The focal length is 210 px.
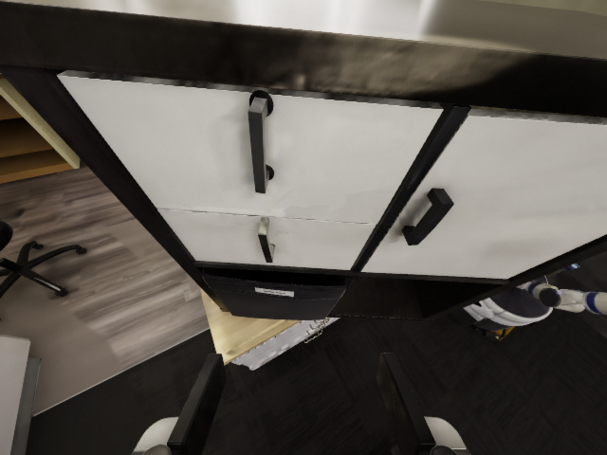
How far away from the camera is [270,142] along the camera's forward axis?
0.21 metres

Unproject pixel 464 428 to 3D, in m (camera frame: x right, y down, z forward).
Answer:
(0.972, 1.219, 1.243)

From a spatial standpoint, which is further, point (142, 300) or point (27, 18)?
point (142, 300)

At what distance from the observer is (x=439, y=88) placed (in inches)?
6.33

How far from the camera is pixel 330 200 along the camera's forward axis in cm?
27.2

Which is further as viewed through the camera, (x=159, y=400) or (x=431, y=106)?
(x=159, y=400)

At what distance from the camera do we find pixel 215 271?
1.695ft

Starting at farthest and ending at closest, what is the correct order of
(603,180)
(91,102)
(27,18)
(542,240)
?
(542,240) > (603,180) > (91,102) > (27,18)

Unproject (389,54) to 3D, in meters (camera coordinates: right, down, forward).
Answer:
(0.061, -0.122, 0.145)

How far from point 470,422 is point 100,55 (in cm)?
209.3

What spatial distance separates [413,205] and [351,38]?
0.20 meters

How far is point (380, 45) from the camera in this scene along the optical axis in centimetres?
14.1

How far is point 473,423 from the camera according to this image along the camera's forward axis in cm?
126.1

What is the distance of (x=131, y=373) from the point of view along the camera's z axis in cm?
129.1

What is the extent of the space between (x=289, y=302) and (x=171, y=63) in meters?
0.50

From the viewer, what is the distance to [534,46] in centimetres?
15.2

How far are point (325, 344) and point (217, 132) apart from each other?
1582mm
